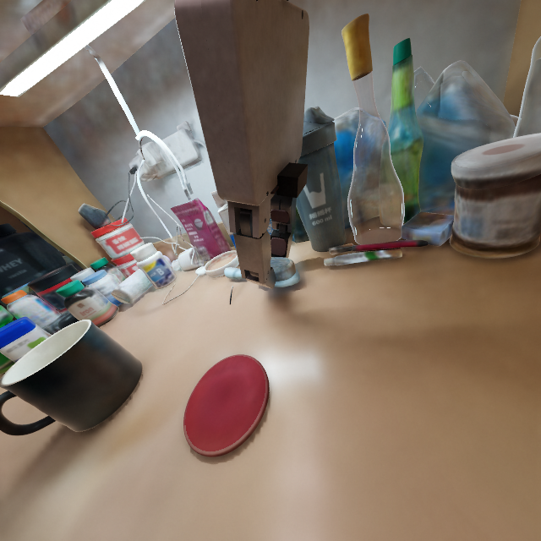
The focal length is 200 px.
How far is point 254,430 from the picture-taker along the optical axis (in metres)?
0.177

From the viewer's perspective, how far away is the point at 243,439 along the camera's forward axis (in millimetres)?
172

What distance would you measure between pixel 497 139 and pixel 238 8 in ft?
1.259

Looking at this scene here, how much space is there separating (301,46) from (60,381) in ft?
1.369

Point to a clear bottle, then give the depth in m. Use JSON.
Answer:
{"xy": [367, 222], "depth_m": 0.323}

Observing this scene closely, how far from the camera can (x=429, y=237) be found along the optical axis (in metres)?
0.292

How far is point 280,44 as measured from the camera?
0.503 feet

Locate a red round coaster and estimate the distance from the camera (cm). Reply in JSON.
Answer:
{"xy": [226, 407], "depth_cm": 19.9}

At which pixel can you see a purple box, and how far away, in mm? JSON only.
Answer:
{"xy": [210, 246], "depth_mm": 546}

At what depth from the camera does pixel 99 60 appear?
332 millimetres

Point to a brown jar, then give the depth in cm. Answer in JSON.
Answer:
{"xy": [480, 230], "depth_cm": 23.1}

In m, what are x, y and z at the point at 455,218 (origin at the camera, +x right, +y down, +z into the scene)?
(0.242, -0.068, 0.262)

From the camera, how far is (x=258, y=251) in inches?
9.14

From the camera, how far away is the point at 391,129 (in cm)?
32.1

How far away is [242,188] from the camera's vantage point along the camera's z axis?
0.570 feet

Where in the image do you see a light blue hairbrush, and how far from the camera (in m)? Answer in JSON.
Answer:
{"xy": [286, 265], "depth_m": 0.323}

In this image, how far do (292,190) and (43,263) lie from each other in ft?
2.702

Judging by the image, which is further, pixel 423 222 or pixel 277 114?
pixel 423 222

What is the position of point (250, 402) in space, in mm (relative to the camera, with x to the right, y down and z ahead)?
(-19, 128, 195)

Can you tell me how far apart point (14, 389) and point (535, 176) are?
0.553m

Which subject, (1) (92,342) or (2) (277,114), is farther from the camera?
(1) (92,342)

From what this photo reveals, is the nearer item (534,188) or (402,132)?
(534,188)
